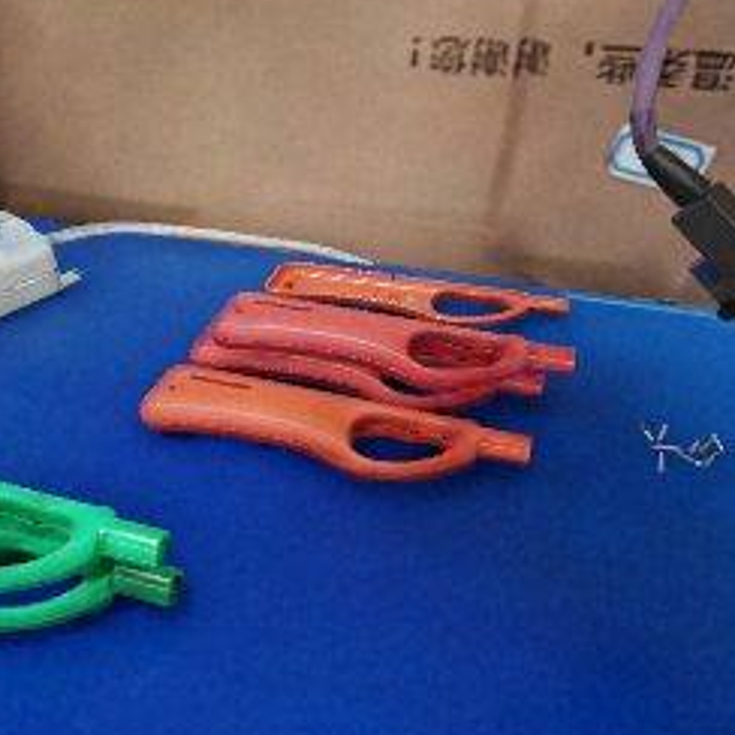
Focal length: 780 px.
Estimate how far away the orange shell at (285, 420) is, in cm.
30.6
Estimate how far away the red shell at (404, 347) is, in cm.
33.0
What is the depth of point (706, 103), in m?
0.363
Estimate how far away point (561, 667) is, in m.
0.228
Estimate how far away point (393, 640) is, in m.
0.236
